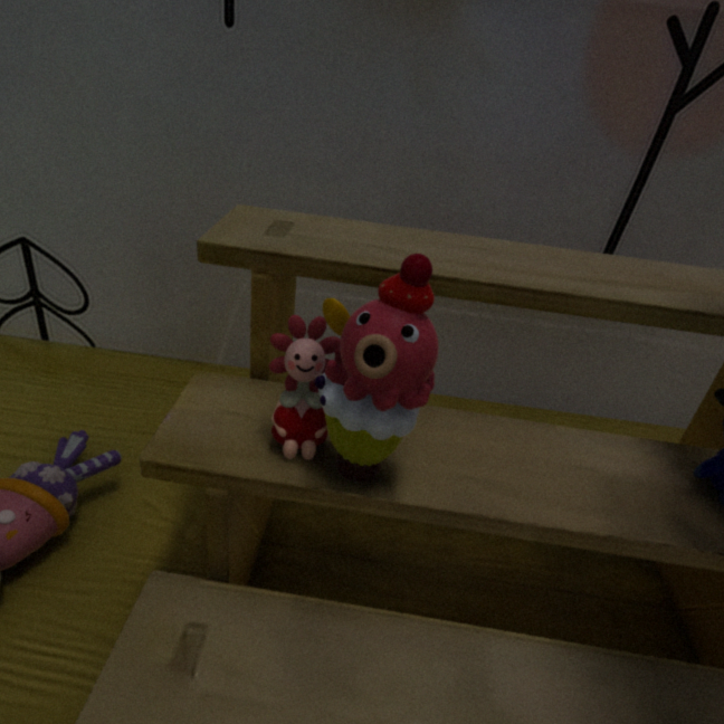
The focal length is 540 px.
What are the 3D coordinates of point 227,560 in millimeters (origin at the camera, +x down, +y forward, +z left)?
(81, 217, 55)

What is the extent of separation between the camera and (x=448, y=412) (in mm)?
243

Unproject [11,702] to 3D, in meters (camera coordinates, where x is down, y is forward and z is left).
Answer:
(0.139, 0.211, 0.143)

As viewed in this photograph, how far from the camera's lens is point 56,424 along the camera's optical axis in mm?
361

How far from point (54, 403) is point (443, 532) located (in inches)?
11.16

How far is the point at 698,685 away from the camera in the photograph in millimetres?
207

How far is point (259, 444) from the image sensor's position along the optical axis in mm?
209

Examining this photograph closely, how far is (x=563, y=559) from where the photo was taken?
0.315m

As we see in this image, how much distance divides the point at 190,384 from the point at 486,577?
7.47 inches

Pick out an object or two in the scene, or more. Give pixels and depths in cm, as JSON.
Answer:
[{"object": "purple pink figurine", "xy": [16, 529], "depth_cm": 25.0}]

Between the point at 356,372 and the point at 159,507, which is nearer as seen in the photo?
the point at 356,372

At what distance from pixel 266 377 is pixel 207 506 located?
0.222 feet

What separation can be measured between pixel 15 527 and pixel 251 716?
15.5cm

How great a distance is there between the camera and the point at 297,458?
0.204 metres

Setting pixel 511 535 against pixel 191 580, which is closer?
pixel 511 535

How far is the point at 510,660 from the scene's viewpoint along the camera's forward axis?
0.205 metres

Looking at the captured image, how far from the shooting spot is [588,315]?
8.65 inches

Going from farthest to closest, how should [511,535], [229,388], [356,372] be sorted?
[229,388] > [511,535] > [356,372]
